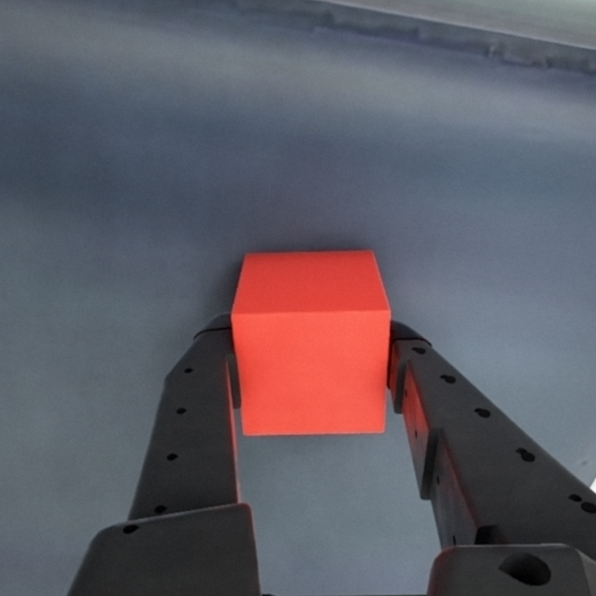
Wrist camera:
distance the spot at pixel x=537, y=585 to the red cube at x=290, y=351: 6.0 centimeters
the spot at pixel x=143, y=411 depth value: 15.0 centimeters
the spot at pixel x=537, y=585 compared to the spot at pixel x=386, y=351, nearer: The spot at pixel x=537, y=585
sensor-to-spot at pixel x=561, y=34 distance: 8.2 centimeters
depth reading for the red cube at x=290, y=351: 10.5 centimeters
